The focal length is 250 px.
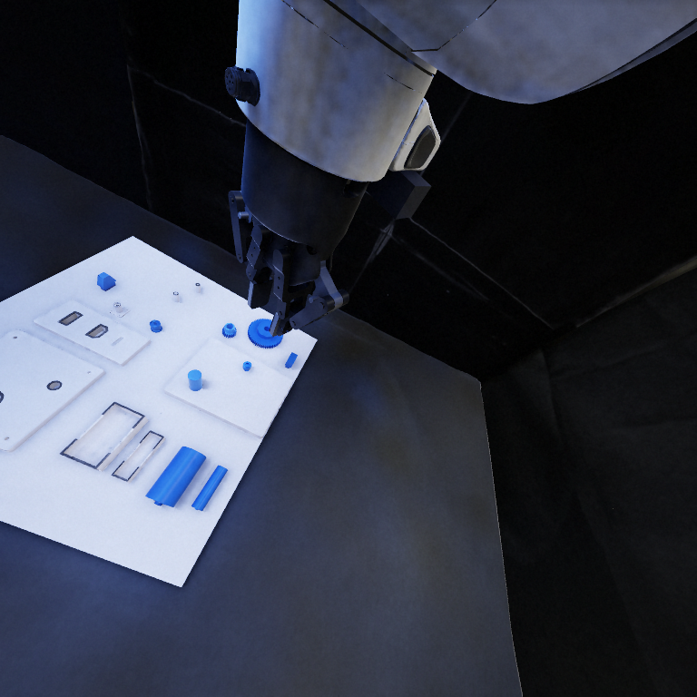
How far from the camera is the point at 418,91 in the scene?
0.110m

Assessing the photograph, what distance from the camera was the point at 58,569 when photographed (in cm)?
24.3

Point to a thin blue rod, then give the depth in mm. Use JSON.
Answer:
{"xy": [211, 483], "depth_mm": 309}

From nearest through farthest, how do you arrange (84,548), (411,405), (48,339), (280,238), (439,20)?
(439,20) < (280,238) < (84,548) < (48,339) < (411,405)

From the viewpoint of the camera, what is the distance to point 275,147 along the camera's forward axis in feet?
0.400

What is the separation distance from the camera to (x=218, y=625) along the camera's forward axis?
267mm

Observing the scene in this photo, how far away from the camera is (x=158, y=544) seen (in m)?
0.274

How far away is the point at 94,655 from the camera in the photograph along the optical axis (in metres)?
0.228

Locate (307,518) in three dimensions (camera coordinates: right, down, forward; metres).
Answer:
(-0.058, 0.239, 0.351)

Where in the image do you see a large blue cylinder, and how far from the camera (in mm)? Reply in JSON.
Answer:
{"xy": [186, 458], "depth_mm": 296}

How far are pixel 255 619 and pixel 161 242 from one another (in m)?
0.603

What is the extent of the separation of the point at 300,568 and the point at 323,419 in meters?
0.196

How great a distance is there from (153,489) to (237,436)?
0.106 meters

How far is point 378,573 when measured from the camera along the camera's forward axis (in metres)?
0.353

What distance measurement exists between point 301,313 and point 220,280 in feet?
1.224

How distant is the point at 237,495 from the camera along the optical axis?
331 mm

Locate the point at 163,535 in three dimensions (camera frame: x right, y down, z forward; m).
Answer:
(-0.207, 0.210, 0.280)

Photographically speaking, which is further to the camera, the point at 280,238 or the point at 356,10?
the point at 280,238

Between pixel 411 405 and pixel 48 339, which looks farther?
pixel 411 405
